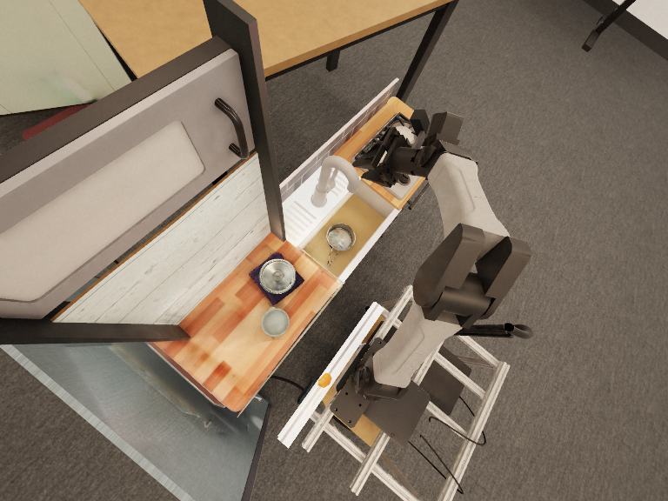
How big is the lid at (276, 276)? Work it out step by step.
Actual span ≈ 9.3 cm
Edge pixels: (259, 276), (295, 276)
Span in pixels = 295 - 259 = 36 px
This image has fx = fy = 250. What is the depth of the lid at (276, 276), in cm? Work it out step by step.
Depth = focal length × actual span / span in pixels = 250 × 9.3 / 36 = 64.6 cm
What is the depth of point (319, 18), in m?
0.71
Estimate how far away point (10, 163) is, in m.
0.18
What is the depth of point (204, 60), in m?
0.23
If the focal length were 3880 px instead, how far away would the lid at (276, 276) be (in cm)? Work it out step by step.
Depth = focal length × actual span / span in pixels = 3880 × 9.3 / 36 = 1002.3 cm
